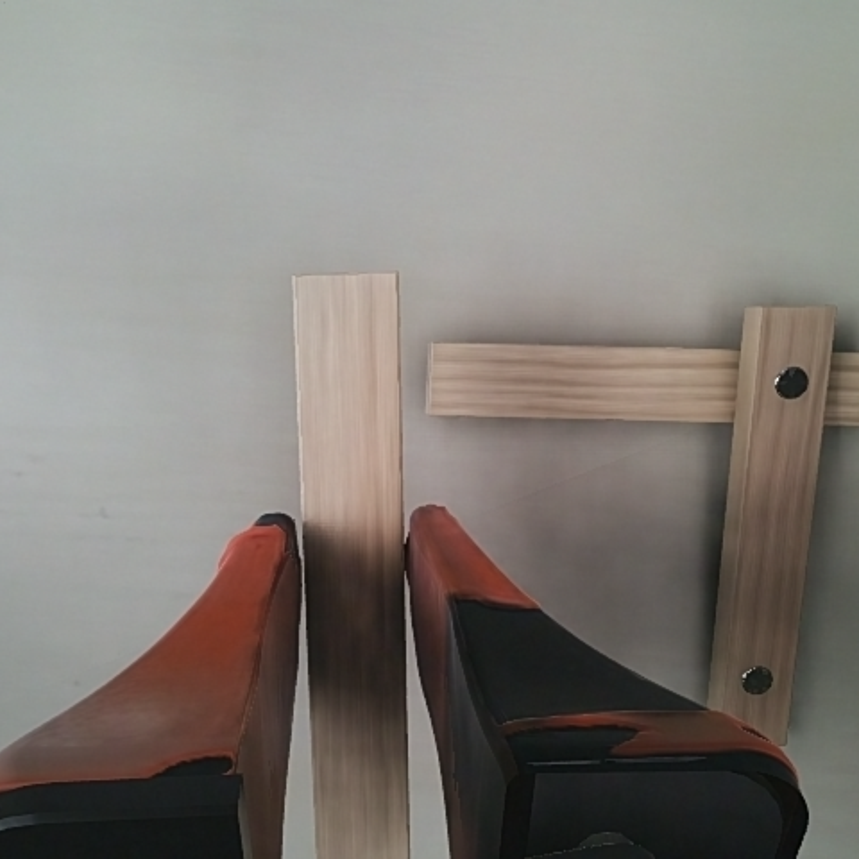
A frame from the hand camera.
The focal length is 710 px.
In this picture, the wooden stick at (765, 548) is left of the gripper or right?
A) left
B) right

B

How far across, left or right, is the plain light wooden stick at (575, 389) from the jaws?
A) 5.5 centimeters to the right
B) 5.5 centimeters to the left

A

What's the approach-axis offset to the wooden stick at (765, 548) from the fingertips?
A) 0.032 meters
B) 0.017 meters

A

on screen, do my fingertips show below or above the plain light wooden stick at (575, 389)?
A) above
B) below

B

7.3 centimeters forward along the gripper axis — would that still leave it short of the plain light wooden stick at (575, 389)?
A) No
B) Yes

A

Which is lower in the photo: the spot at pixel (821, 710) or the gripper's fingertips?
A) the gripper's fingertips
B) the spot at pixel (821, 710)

B

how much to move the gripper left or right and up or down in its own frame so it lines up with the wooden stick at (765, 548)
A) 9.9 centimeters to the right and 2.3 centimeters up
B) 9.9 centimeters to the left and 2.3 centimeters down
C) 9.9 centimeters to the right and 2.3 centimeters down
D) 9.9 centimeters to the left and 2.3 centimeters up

C

